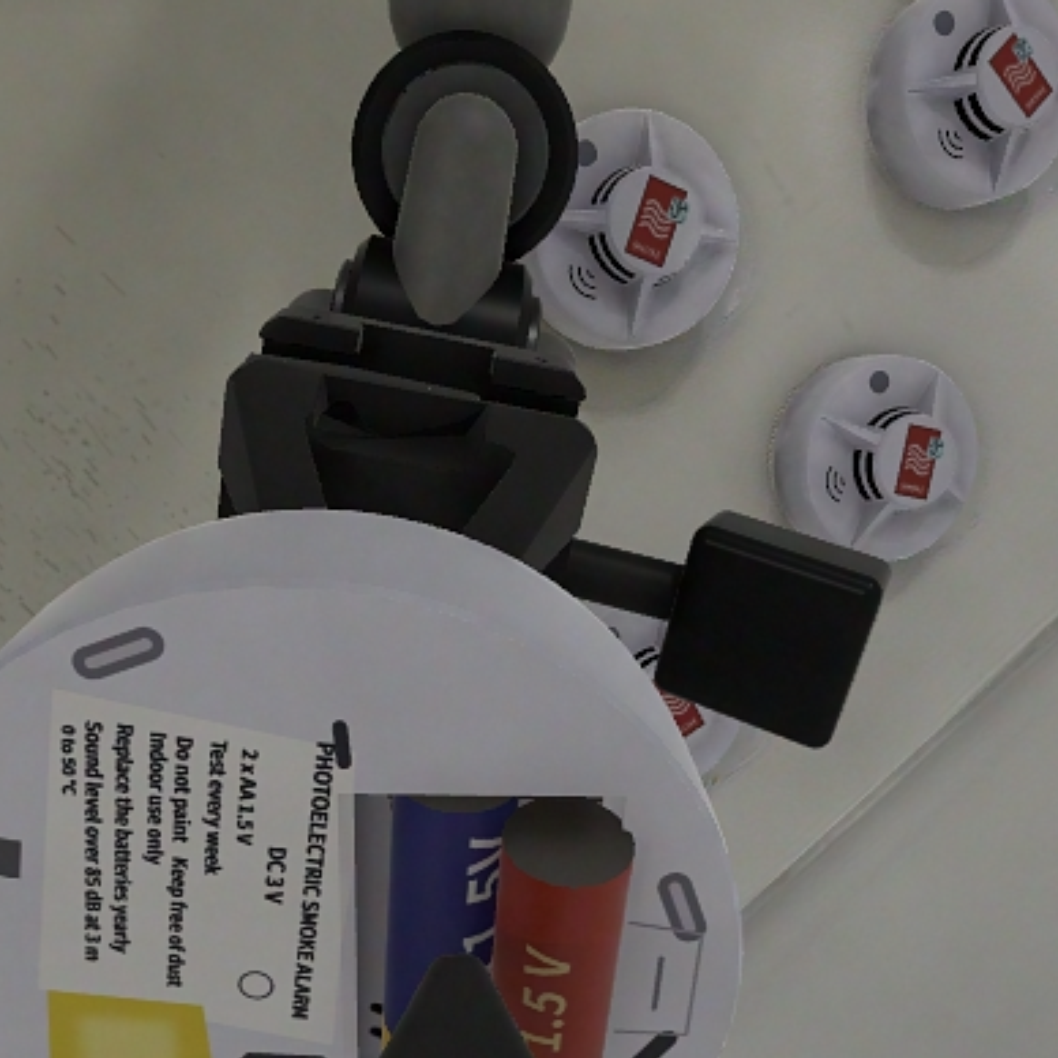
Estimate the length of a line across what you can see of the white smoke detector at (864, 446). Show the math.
Physical size ≈ 9.8 cm
Edge pixels: (783, 420), (973, 483)
Size in the image = √((973 - 783)² + (483 - 420)²) = 200 px
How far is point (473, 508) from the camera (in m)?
0.192
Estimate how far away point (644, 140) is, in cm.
44.1
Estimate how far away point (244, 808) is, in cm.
11.1
